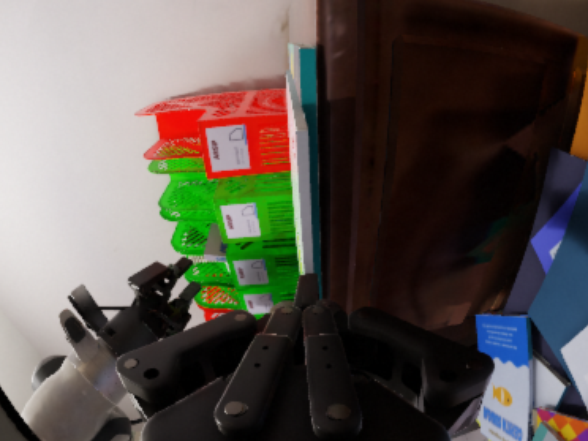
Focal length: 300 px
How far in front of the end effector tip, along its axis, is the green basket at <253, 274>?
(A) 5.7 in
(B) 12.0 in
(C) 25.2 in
(B)
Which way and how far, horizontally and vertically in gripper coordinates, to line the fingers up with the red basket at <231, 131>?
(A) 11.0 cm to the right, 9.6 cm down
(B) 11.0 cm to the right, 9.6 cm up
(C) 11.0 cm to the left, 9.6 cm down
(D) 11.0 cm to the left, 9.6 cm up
(D)
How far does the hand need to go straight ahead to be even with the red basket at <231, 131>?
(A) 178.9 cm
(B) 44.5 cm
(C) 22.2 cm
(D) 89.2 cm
(C)
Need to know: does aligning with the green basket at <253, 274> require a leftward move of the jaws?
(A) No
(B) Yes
(B)
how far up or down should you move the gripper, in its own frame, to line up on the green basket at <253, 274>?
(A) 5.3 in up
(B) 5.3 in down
(B)
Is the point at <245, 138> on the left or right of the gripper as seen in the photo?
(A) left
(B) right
(A)
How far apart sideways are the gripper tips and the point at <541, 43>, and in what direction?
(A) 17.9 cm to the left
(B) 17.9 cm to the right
(B)
